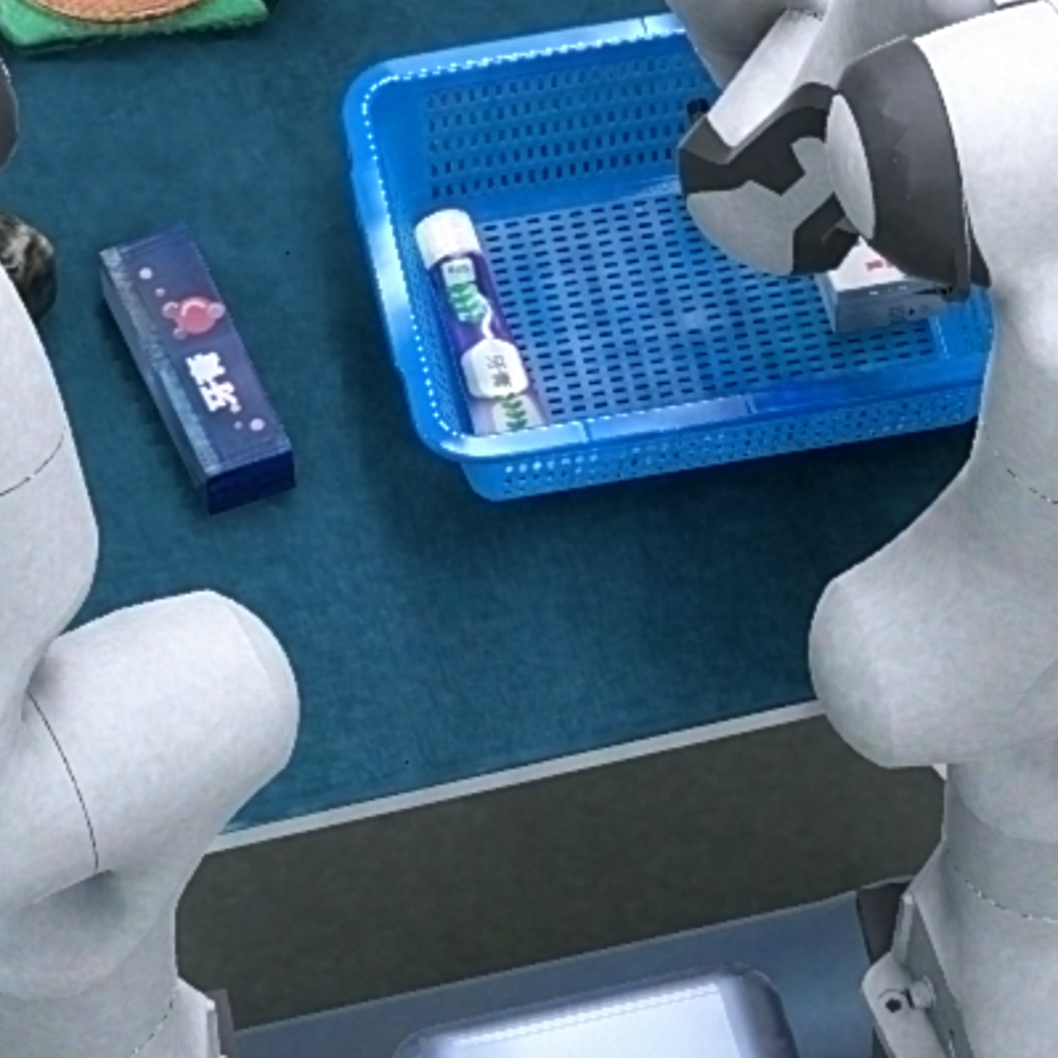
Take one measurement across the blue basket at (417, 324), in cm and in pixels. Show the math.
True size ≈ 25.4 cm
Edges: (633, 18), (707, 466)
Size in the image = √((707 - 633)² + (466 - 18)²) = 454 px
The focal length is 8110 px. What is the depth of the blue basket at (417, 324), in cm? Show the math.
Distance from the camera = focal length × true size / size in the image = 8110 × 25.4 / 454 = 453.7 cm
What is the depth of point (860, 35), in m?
3.81
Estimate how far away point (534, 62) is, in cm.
440.4
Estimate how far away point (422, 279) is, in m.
4.43
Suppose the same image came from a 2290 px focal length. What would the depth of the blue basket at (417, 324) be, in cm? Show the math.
Distance from the camera = focal length × true size / size in the image = 2290 × 25.4 / 454 = 128.1 cm
